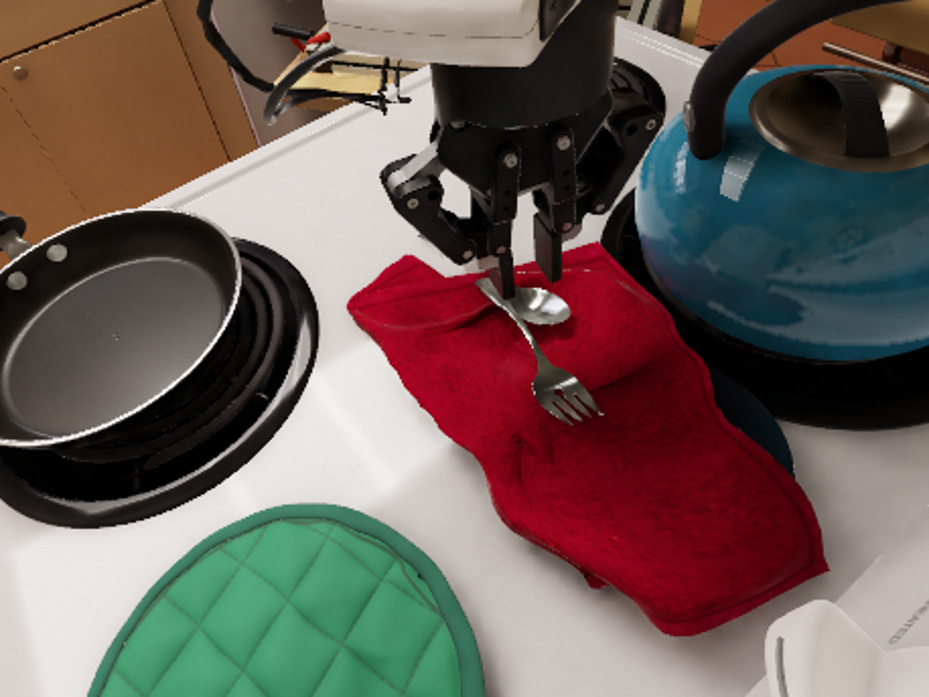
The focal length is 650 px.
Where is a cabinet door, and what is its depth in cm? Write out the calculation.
Location: (138, 94)
Endpoints: (42, 145), (196, 82)
Size in pixels = sqrt((196 - 42)^2 + (145 - 82)^2) = 166 px
Physical size: about 38.5 cm
Distance = focal length * physical size / size in pixels = 650 * 38.5 / 166 = 150.8 cm
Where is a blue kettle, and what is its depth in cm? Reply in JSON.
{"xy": [759, 278], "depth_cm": 34.2}
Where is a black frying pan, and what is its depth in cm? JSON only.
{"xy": [165, 298], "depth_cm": 48.8}
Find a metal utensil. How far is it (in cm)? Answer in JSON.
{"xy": [544, 377], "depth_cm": 37.6}
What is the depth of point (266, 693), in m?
0.29
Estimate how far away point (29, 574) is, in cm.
37.1
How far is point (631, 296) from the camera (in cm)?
41.4
